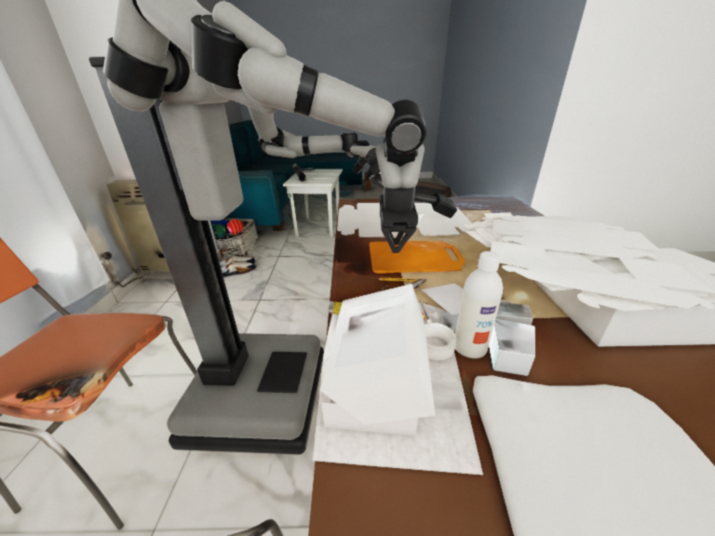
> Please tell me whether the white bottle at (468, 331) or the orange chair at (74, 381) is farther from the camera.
The orange chair
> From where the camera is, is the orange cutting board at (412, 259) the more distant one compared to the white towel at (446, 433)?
Yes
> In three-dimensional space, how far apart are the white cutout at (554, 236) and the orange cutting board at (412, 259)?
31.6 cm
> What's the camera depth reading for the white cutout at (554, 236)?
67.8 cm
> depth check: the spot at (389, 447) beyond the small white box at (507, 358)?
No
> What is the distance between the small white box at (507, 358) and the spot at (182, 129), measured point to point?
81.7 cm
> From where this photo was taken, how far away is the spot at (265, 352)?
130.8 cm
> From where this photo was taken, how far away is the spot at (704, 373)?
46.9 cm
